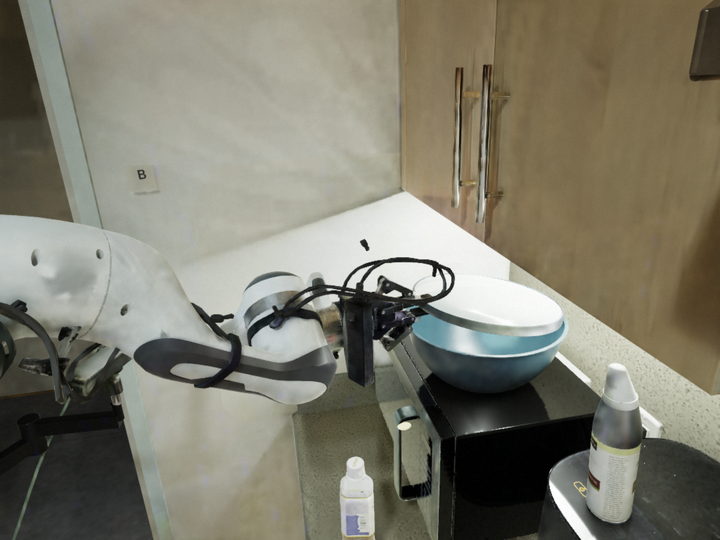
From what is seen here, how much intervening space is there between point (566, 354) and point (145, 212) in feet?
3.201

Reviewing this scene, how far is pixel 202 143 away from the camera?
3.414 feet

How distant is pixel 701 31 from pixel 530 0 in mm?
424

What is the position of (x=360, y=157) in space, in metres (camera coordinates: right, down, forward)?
(0.001, -0.257, 1.117)

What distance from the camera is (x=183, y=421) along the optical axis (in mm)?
1263

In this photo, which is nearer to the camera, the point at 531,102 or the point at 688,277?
the point at 688,277

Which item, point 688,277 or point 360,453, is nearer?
point 688,277

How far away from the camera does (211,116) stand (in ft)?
3.365

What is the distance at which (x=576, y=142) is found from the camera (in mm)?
500

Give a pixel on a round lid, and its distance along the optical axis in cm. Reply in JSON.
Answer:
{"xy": [470, 301], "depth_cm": 84.9}

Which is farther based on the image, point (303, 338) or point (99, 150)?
point (99, 150)

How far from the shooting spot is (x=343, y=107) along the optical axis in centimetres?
107.1

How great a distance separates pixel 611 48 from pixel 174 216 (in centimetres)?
91.0

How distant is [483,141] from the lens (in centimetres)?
63.3

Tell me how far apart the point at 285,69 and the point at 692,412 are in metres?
0.965

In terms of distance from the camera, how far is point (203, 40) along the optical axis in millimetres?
974

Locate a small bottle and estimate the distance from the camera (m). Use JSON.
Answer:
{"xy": [351, 503], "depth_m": 0.827}

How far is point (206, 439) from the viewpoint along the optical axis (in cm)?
129.5

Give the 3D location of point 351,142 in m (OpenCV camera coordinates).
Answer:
(-0.020, -0.288, 1.101)
